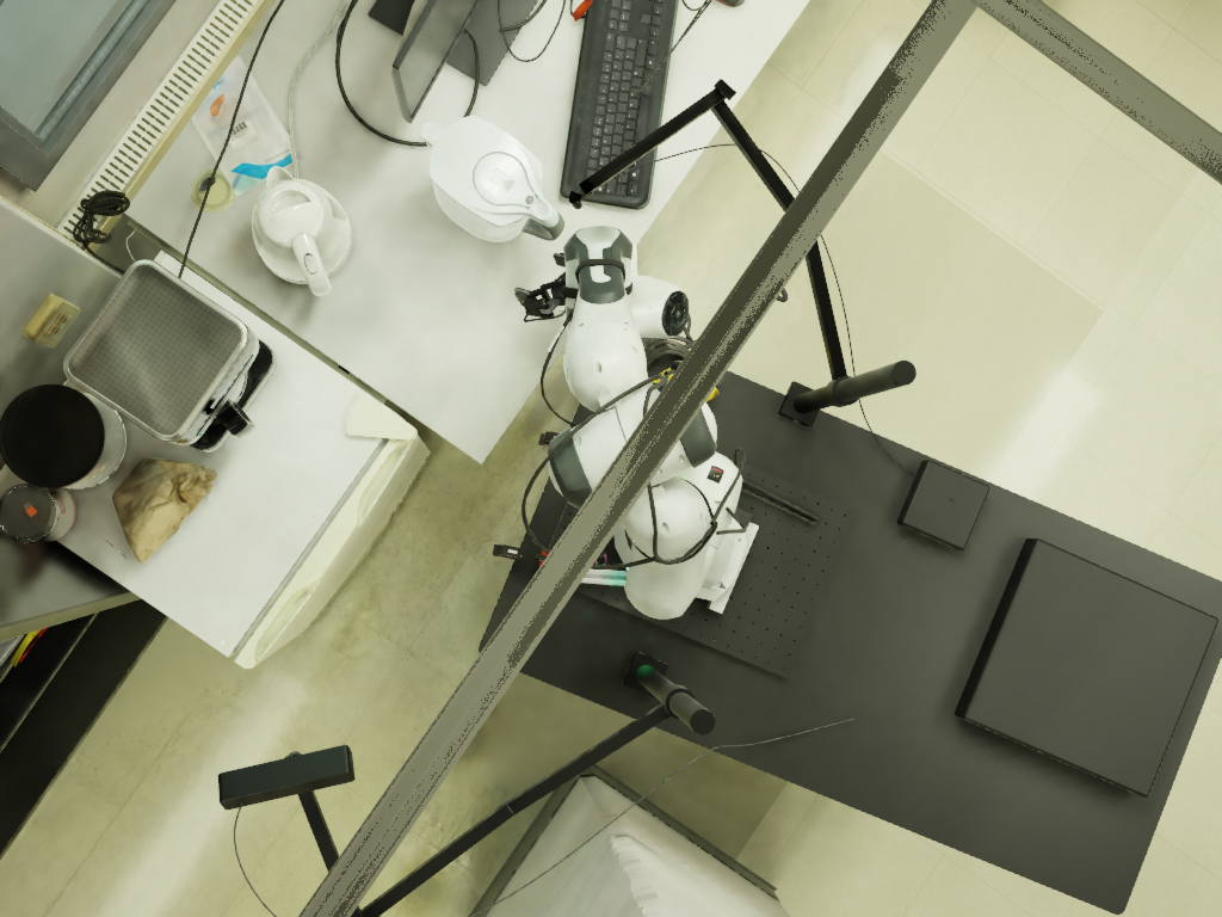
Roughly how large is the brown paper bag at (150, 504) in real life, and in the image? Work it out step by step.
Actual span ≈ 15.1 cm
Edges: (124, 534), (188, 462)
Span in the image = √((188 - 124)² + (534 - 462)²) = 96 px
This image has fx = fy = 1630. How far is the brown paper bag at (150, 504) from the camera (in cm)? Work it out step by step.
Distance from the camera = focal length × actual span / span in the image = 1630 × 15.1 / 96 = 256.4 cm
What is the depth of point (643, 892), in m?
2.448
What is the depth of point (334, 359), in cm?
280.9
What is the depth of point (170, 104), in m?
2.656
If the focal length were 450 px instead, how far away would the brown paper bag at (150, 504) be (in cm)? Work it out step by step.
Distance from the camera = focal length × actual span / span in the image = 450 × 15.1 / 96 = 70.8 cm
